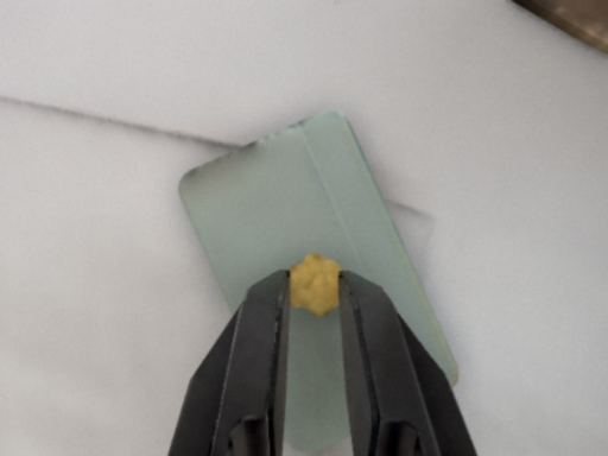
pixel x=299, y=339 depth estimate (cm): 11.6
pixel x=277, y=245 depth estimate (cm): 11.6
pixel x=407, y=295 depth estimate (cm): 11.6
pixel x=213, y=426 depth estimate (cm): 6.3
